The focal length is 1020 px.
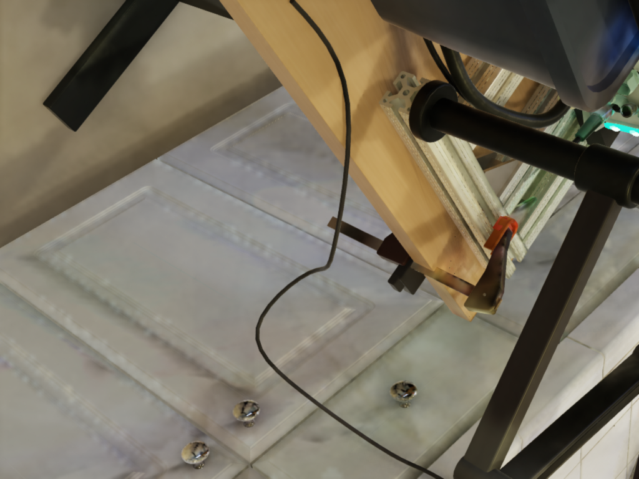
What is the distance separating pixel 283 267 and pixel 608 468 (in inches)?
19.39

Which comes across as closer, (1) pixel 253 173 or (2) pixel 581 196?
(2) pixel 581 196

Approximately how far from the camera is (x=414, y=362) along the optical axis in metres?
1.188

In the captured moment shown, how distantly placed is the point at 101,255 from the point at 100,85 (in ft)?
1.036

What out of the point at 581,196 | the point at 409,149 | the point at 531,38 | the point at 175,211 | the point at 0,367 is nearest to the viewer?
the point at 531,38

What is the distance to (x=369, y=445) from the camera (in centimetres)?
109.5

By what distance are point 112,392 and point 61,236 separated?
36.4cm

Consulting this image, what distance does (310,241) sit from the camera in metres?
1.406

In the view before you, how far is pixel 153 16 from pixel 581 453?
3.098 feet

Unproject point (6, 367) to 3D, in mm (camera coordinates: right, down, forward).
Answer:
(-392, 160, 1273)

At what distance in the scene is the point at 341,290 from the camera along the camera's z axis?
1.316 metres

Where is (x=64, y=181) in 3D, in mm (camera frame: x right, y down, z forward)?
(-416, -95, 1659)

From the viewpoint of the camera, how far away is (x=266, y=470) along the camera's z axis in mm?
1090

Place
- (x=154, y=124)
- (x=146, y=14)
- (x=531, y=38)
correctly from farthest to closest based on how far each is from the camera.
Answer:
(x=154, y=124) → (x=146, y=14) → (x=531, y=38)

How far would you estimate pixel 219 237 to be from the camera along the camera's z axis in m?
1.444

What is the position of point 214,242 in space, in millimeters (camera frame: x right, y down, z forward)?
(-147, 4, 1432)

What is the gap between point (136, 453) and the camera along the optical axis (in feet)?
3.721

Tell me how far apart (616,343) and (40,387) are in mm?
687

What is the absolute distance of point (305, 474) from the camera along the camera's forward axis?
1.073 metres

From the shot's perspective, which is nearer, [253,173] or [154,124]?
[253,173]

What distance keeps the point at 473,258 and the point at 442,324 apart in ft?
0.491

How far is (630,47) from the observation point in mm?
769
